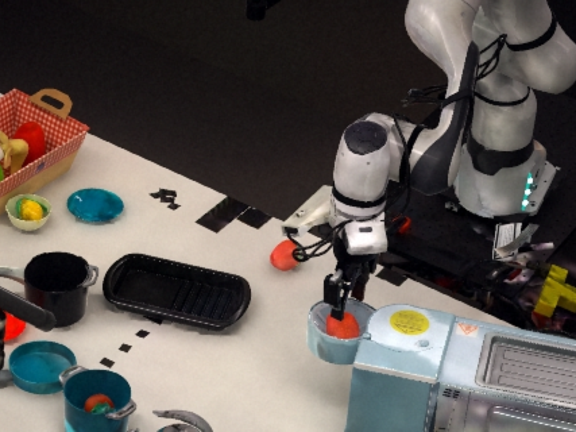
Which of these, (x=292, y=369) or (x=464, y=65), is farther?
(x=292, y=369)

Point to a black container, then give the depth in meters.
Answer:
[61, 288], 4.781 meters

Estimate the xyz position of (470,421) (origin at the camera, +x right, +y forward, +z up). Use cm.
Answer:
(29.4, 439.7, -33.2)

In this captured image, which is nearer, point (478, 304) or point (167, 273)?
point (167, 273)

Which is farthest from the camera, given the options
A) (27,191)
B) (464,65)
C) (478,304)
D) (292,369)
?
(478,304)

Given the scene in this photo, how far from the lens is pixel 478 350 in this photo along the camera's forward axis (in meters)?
4.436

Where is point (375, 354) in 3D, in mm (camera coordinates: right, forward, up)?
(141, 4396, -223)

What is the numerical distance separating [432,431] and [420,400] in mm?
152

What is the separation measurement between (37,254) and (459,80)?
3.047 ft

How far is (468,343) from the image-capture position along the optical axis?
4448 millimetres

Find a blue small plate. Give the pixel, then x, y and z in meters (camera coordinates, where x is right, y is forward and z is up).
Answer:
[109, 208], at (-0.326, 4.992, 0.014)

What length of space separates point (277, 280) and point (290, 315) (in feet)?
0.330

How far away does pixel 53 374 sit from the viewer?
4.606 meters

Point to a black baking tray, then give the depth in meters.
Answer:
[219, 292], 4.825 meters

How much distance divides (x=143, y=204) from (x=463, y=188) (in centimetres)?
58.8

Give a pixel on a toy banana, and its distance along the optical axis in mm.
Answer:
(3,149), 4930 mm

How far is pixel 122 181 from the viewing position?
5.069m

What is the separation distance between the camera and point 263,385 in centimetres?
463.4

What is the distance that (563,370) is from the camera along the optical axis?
442.7 cm

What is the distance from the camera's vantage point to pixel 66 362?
463.4cm

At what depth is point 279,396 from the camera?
181.69 inches
